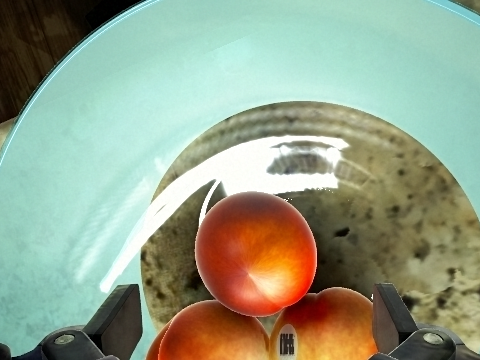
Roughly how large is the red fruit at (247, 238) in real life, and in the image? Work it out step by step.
Real size ≈ 6.4 cm
Endpoints: (227, 197), (282, 307)
Size in pixels = √((282 − 227)² + (307 − 197)²) = 123 px
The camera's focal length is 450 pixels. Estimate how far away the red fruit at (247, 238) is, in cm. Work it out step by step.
Distance from the camera = focal length × real size ÷ size in pixels = 450 × 6.4 ÷ 123 = 23.4 cm
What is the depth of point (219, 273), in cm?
22.4
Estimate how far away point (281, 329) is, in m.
0.235
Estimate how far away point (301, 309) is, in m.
0.237
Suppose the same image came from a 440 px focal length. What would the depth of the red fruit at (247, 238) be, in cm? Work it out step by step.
Distance from the camera = focal length × real size ÷ size in pixels = 440 × 6.4 ÷ 123 = 22.9 cm
